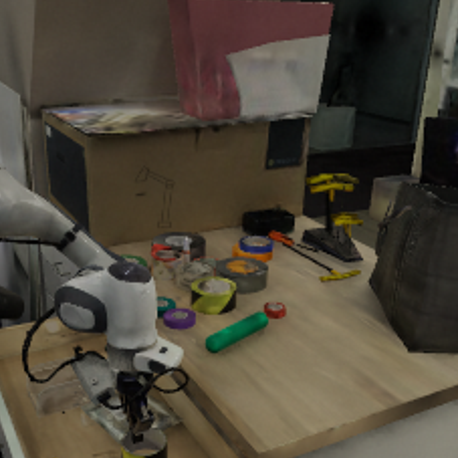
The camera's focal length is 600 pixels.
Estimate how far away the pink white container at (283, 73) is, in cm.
195.7
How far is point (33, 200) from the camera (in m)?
1.043
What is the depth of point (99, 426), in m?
1.281
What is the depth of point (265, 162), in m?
1.944
